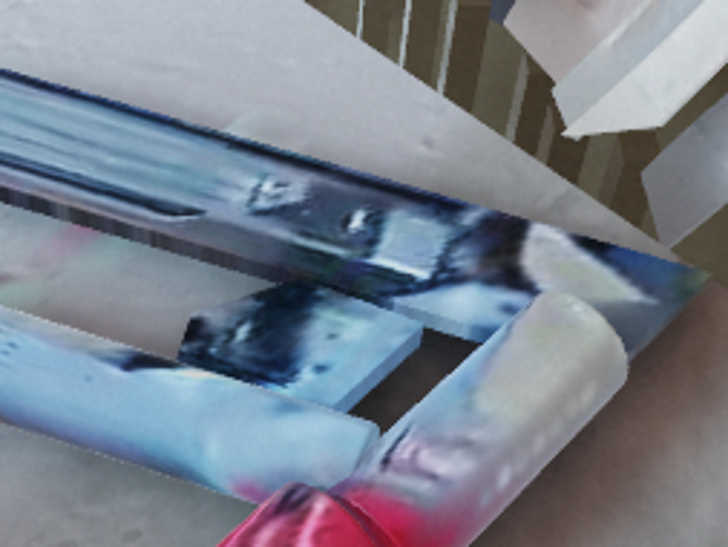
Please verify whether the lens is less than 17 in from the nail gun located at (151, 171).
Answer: Nope
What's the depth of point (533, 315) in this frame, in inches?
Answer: Around 26.0 in.
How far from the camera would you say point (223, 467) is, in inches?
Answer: Its depth is about 24.5 in.
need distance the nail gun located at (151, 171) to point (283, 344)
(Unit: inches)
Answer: ~5.0 in
